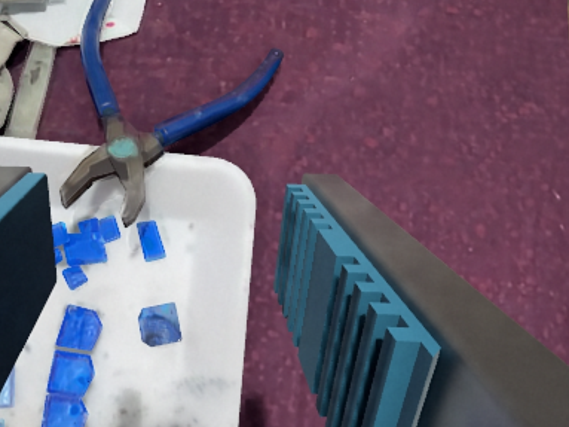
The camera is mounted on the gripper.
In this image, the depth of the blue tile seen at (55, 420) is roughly 18.8 cm.
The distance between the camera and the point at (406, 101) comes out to 28.6 cm.
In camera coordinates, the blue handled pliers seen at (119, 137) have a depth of 21.0 cm.
